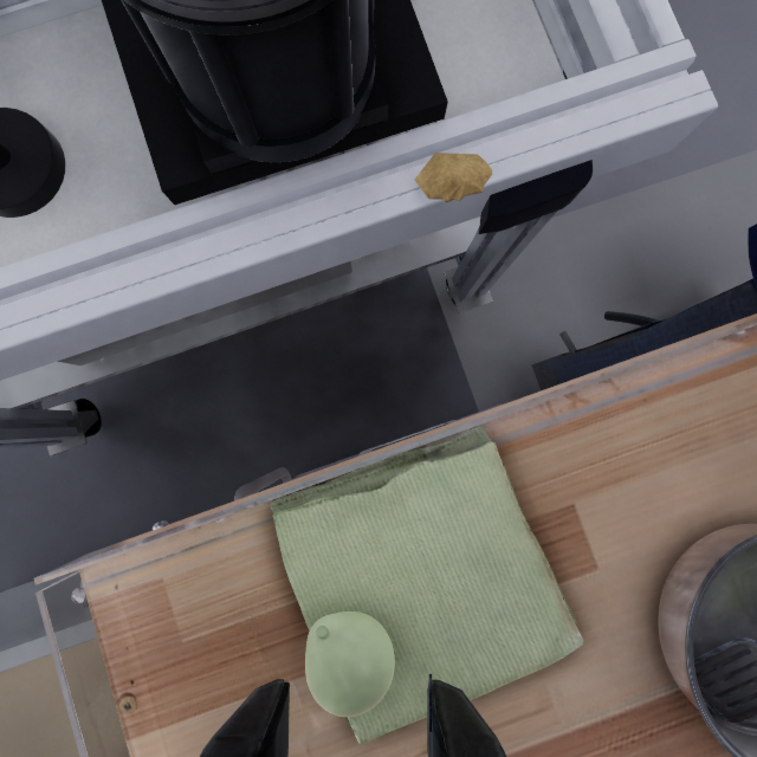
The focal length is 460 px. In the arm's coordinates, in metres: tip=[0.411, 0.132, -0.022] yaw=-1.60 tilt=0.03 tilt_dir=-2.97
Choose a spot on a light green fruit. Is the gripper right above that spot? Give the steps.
Light green fruit: pixel (363, 653)
Spot straight below the gripper: (359, 695)
Offset right in the picture ≈ 0.002 m
Offset up in the picture ≈ 0.014 m
Picture right, in the arm's axes = (cos(yaw), sin(yaw)) = (cos(-1.60), sin(-1.60)) = (-0.029, -1.000)
Picture up, in the arm's axes = (-sin(yaw), cos(yaw)) = (1.000, -0.029)
Move = offset right · picture right + offset up · picture up = 0.002 · (-0.029, -1.000) + 0.014 · (1.000, -0.029) = (0.014, -0.002) m
Target = tip + move = (0.411, 0.132) + (0.014, -0.002) = (0.425, 0.130) m
Length of the move = √(0.014² + (-0.002)²) = 0.014 m
Lined up (within 0.02 m)? 0.014 < 0.02, so yes
